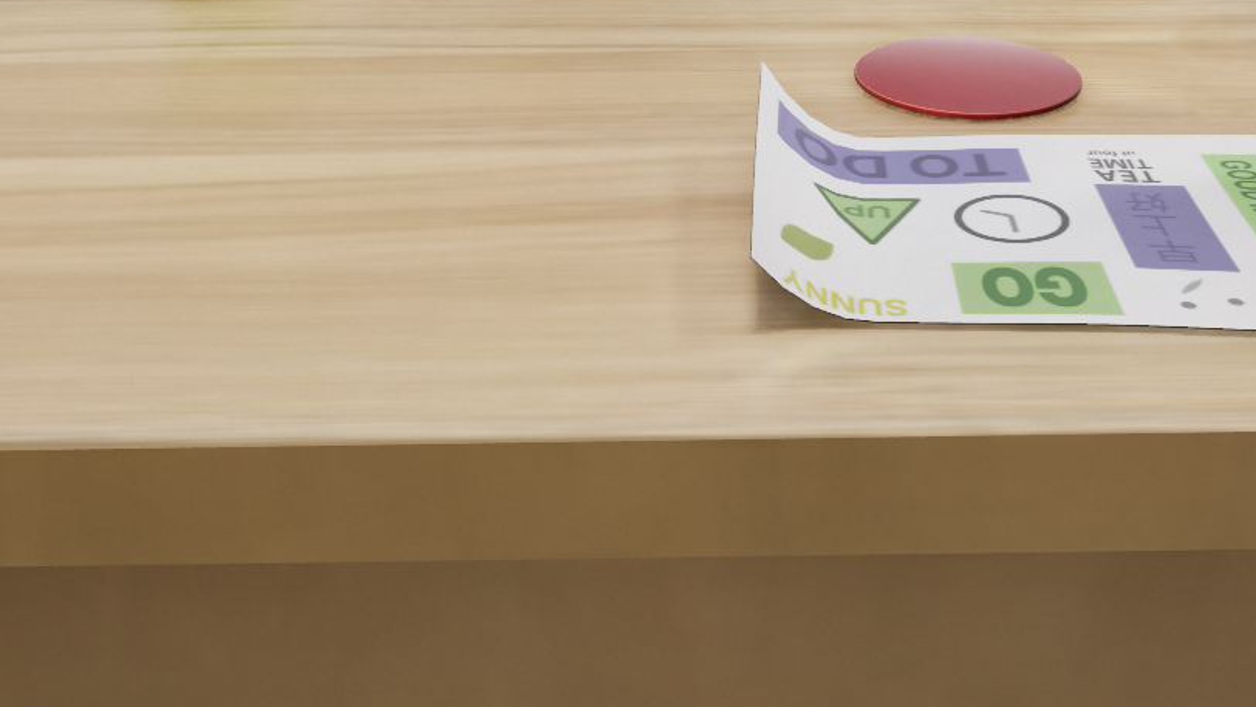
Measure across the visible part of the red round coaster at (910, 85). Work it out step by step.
True size ~ 8.8 cm
Edges: (855, 78), (1082, 78)
Apparent size = 1082 - 855 = 227 px
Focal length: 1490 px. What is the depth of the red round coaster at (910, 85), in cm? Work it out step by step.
Distance from the camera = focal length * true size / apparent size = 1490 * 8.8 / 227 = 57.8 cm
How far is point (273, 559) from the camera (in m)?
0.389
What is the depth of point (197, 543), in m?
0.387
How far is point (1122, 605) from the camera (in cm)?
44.7
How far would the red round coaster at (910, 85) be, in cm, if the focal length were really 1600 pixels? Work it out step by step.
Distance from the camera = focal length * true size / apparent size = 1600 * 8.8 / 227 = 62.0 cm
